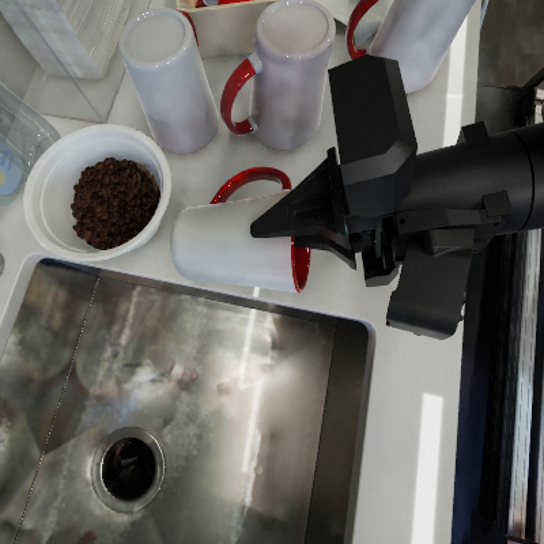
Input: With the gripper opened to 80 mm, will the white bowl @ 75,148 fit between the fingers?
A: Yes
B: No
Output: B: No
